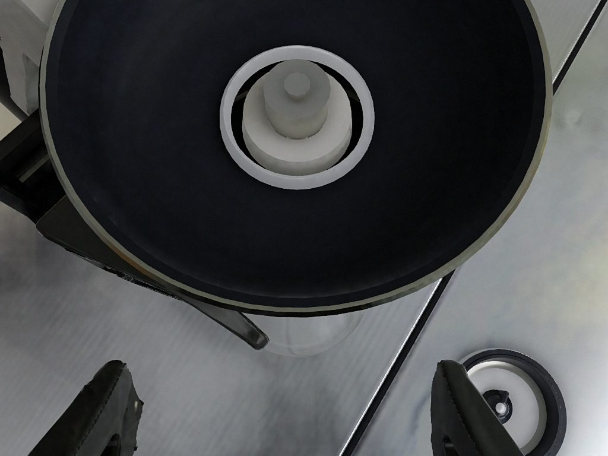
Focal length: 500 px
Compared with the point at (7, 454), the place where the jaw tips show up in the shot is higher.
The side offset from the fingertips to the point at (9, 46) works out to 5.9 centimetres to the left.
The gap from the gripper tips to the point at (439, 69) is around 7.3 centimetres.
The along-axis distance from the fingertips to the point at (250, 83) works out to 3.7 centimetres.
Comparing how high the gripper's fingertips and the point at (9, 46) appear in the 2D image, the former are lower.
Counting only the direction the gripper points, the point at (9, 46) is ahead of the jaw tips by 4.6 centimetres.
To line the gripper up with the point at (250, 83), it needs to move 0.6 centimetres to the left.
